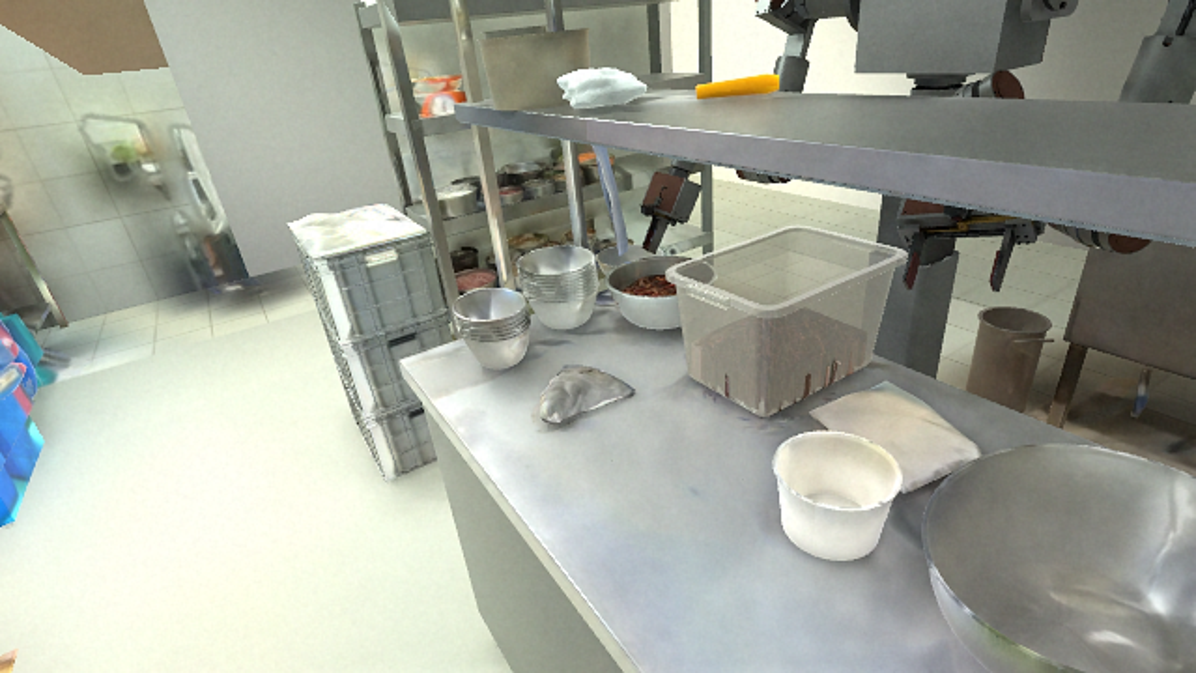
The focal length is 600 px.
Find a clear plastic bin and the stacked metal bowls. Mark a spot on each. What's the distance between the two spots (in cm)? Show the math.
Clear plastic bin: pixel (789, 292), depth ≈ 116.2 cm
Stacked metal bowls: pixel (471, 309), depth ≈ 120.4 cm
Offset in the image plane ≈ 62.4 cm
Depth offset = 120.4 - 116.2 = 4.2 cm
Distance = √(offset in the image plane² + depth offset²) = √(62.4² + 4.2²) = 62.5 cm
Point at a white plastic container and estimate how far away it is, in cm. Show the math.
Position in the image: (836, 488)
Edges: (804, 551), (853, 434)
Size in pixels = √((853 - 804)² + (551 - 434)²) = 127 px
Actual size ≈ 15.7 cm
Distance from the camera = focal length × actual size / size in pixels = 600 × 15.7 / 127 = 74.2 cm
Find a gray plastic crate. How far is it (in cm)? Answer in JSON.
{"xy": [404, 273], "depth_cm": 197.3}
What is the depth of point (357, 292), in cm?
191.5
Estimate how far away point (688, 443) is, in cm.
90.9
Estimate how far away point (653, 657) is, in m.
0.61
